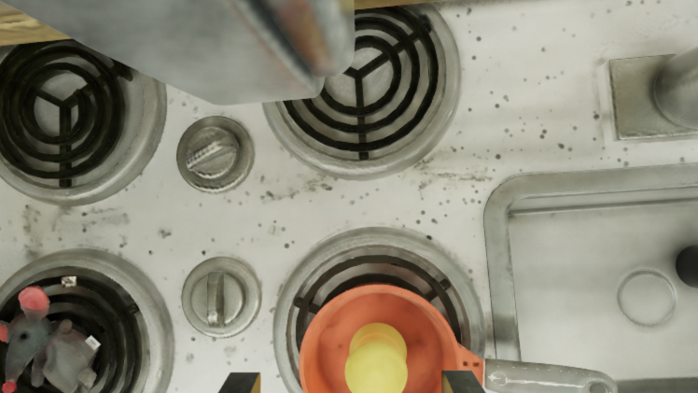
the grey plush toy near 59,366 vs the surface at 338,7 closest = The surface at 338,7.
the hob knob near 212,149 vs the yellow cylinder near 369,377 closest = The yellow cylinder.
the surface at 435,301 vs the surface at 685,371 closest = The surface at 435,301.
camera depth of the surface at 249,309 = 32.8 cm.
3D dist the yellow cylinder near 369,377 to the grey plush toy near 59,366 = 19.5 cm.
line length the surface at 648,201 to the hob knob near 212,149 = 31.9 cm.
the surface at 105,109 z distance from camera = 33.4 cm.
